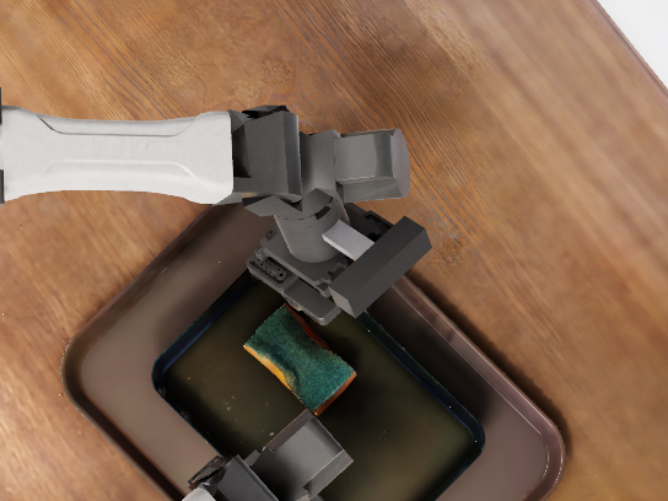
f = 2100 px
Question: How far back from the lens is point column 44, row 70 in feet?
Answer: 6.5

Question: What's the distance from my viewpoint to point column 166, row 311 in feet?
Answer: 6.3

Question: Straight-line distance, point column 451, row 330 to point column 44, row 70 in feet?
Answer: 1.5

